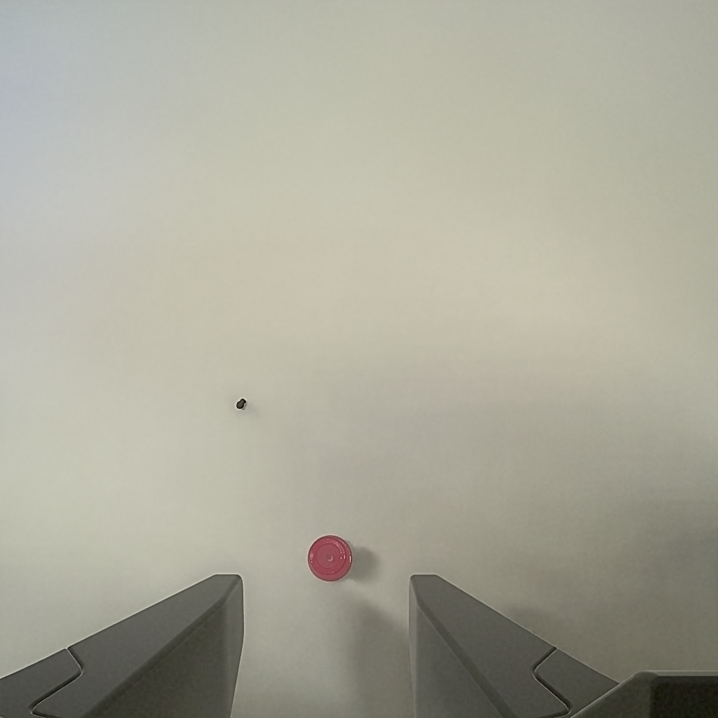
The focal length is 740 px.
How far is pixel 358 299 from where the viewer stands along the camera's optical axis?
165 mm

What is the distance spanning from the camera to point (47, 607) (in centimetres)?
14.7

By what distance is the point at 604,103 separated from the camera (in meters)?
0.180

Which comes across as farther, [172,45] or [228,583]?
[172,45]

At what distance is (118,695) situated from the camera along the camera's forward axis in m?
0.065

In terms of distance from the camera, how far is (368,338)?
6.38 inches

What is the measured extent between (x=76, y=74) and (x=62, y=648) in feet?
0.438

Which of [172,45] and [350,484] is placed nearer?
[350,484]

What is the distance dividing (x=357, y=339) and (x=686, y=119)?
98 millimetres

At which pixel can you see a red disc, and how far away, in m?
[336, 556], 0.135 m

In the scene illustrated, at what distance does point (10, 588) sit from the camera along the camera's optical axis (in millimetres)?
149

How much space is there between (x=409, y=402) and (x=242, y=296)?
0.044 metres

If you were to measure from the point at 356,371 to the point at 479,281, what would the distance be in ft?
0.114

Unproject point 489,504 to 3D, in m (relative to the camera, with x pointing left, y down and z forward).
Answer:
(-0.027, 0.030, 0.151)

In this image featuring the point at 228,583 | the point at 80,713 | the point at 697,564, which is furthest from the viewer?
the point at 697,564

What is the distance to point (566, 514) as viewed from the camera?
150 mm

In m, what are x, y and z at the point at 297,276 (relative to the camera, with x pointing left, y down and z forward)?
(0.014, -0.019, 0.167)

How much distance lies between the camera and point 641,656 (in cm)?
14.2
